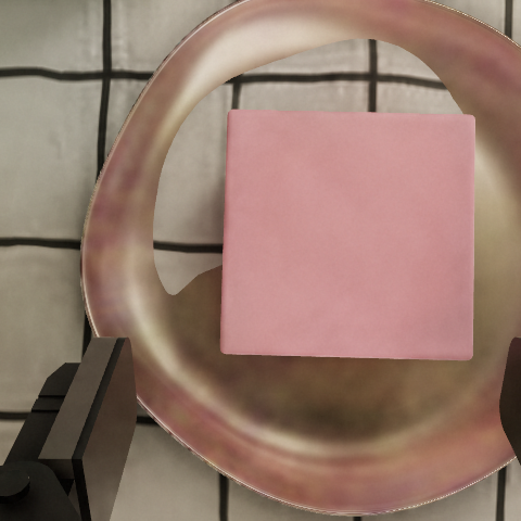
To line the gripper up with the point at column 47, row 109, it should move 7.3 cm to the left and 3.7 cm up.
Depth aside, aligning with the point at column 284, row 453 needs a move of 0.6 cm to the left and 4.3 cm down.
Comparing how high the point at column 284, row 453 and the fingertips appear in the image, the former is lower.
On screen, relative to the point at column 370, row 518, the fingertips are higher.
